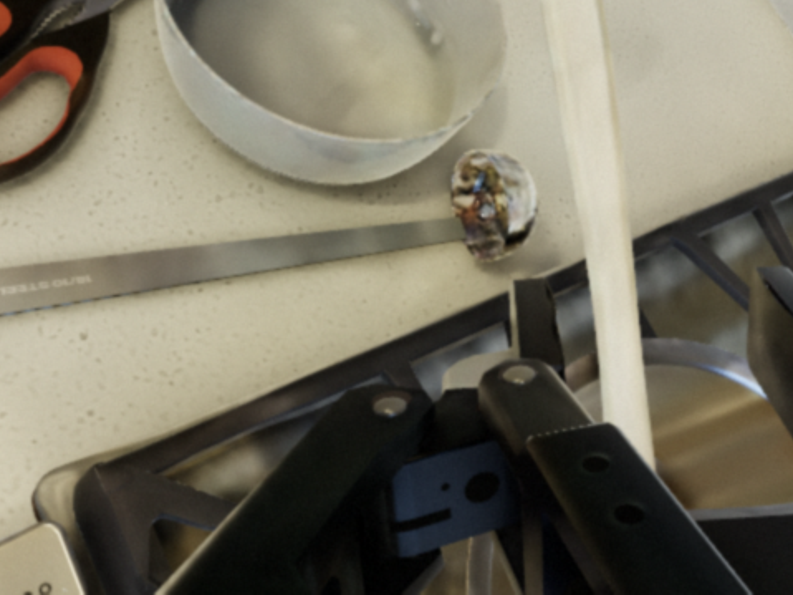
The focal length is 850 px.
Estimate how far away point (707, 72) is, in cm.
62.5
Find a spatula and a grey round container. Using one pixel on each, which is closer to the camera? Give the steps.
Spatula: pixel (590, 75), depth ≈ 26.2 cm
Grey round container: pixel (318, 35), depth ≈ 48.0 cm
Depths: 26.2 < 48.0
Answer: spatula
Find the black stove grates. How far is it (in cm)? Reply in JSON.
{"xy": [113, 517], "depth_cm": 30.2}
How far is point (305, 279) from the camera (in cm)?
41.9
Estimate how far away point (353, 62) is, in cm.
48.2
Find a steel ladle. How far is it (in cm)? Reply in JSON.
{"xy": [492, 212], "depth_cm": 47.4}
